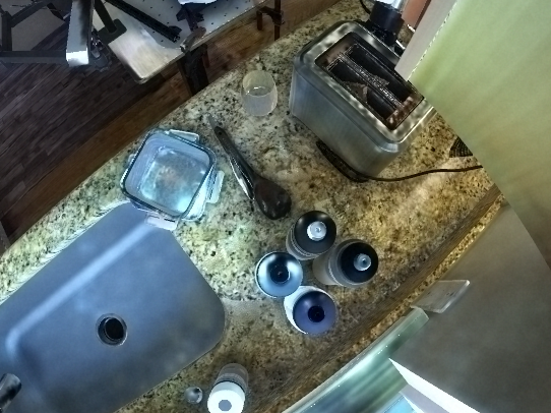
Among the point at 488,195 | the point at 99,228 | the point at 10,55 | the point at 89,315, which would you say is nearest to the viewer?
the point at 10,55

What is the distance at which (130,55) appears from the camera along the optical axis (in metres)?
0.914

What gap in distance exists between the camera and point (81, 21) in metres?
0.456

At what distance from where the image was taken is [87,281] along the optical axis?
93.5cm

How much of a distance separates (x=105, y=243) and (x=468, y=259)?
89.3cm

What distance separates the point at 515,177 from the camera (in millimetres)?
249

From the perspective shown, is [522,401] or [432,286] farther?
[432,286]

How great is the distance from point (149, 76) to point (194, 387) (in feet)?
2.667

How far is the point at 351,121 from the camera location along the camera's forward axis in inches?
23.34

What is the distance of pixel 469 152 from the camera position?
66.0cm

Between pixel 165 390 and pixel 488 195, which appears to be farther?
pixel 488 195

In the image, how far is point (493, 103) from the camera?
0.224 m

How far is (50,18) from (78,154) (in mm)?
928

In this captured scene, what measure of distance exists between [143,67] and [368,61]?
2.067ft

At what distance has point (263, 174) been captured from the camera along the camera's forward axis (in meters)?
0.758

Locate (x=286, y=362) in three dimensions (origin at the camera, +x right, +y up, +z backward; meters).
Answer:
(0.028, -0.322, -0.683)

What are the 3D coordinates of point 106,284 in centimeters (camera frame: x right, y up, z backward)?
(-49.3, -23.4, -93.8)
